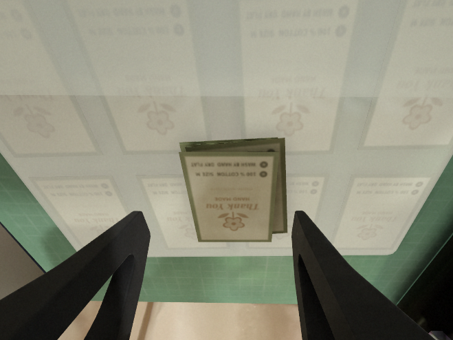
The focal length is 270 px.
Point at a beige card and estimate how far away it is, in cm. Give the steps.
Pixel: (242, 214)
Opposite edges: (188, 196), (275, 196)
Apparent size = 275 - 188 = 87 px
Real size ≈ 4.4 cm
Depth = focal length * real size / apparent size = 270 * 4.4 / 87 = 13.7 cm
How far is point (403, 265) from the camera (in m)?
0.197
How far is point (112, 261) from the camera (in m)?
0.075
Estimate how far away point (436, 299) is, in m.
0.181
